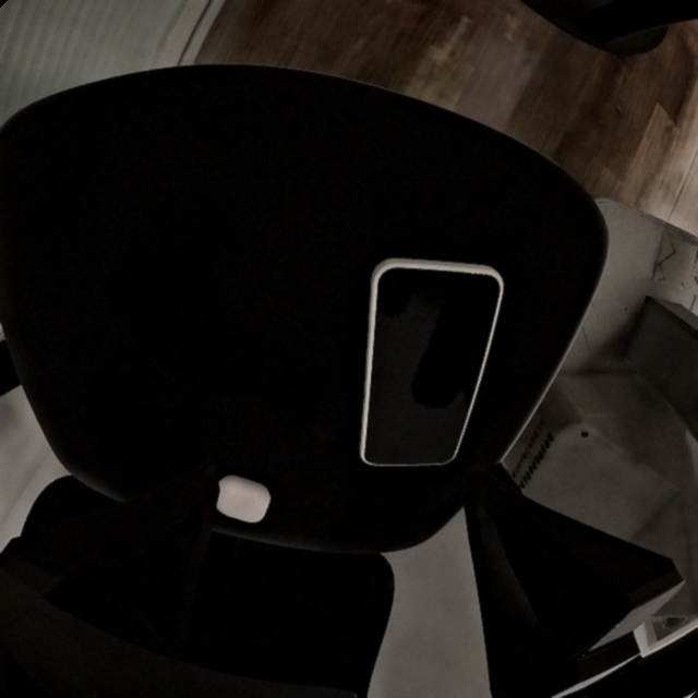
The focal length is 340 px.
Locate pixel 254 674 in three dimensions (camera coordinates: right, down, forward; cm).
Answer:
(-11.0, 37.8, 24.8)

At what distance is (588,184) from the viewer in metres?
0.516

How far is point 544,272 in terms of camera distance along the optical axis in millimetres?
185

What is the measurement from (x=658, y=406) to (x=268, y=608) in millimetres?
661

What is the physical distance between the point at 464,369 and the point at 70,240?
0.291 m

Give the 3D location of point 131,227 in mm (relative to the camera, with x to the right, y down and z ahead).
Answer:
(-138, -77, 173)

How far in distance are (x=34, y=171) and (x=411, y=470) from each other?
395 mm

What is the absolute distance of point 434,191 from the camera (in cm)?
16.4

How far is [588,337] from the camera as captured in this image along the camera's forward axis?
0.425m

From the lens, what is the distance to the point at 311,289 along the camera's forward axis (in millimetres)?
195

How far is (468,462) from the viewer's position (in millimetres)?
276

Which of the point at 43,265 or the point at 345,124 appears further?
the point at 43,265

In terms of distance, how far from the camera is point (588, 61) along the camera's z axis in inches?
14.69

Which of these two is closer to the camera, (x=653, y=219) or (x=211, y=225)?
(x=211, y=225)

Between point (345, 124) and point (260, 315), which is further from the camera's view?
point (260, 315)

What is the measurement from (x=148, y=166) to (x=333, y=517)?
0.346 metres

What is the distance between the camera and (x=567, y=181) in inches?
6.35
